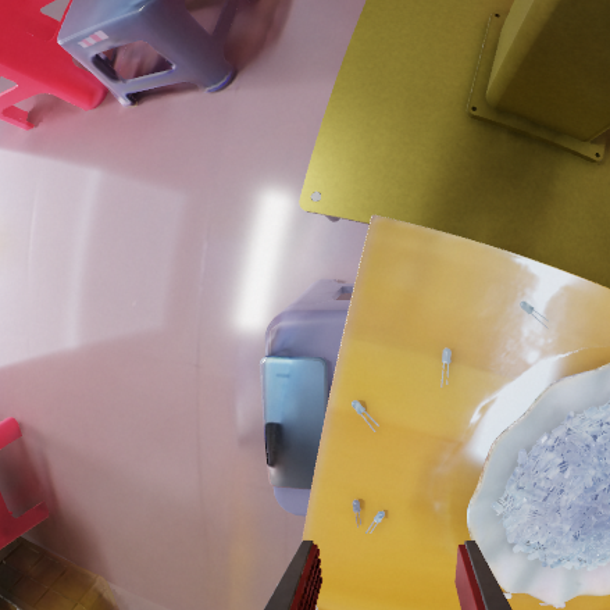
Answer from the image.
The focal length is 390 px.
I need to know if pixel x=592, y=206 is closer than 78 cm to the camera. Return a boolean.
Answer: true
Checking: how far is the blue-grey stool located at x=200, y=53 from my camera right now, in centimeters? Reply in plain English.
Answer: The blue-grey stool located at x=200, y=53 is at a depth of 66.3 cm.
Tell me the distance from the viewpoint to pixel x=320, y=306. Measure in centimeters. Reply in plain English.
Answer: Seen from the camera, pixel x=320, y=306 lies at a depth of 44.0 cm.
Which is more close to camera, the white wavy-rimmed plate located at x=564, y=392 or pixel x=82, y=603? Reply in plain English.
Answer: Comparing how far the white wavy-rimmed plate located at x=564, y=392 and pixel x=82, y=603 are from the camera, the nearer is the white wavy-rimmed plate located at x=564, y=392.
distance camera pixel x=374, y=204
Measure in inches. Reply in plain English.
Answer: From the viewpoint of this photo, pixel x=374, y=204 is 17.4 in away.
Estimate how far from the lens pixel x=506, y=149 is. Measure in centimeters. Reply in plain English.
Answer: Pixel x=506, y=149 sits 40.3 cm from the camera.
